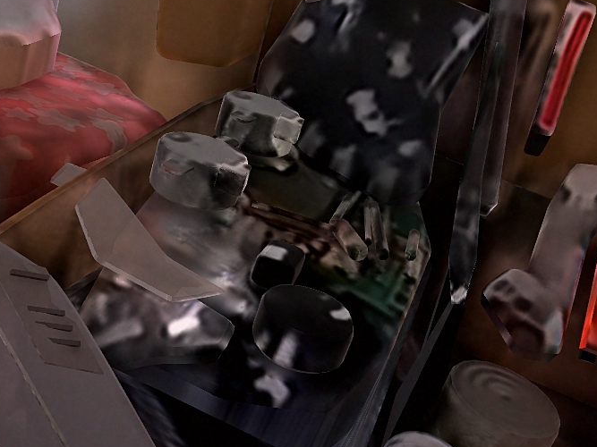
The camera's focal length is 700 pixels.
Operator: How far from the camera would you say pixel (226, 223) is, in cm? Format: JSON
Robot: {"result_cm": 21.5}
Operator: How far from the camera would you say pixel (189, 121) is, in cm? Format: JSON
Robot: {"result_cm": 26.4}
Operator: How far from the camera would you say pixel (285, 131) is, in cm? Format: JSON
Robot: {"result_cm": 23.0}
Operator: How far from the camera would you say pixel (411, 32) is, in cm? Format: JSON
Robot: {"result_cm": 25.4}
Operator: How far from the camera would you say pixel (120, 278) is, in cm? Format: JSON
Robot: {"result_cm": 19.2}
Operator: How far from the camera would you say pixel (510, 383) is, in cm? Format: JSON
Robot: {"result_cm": 26.1}
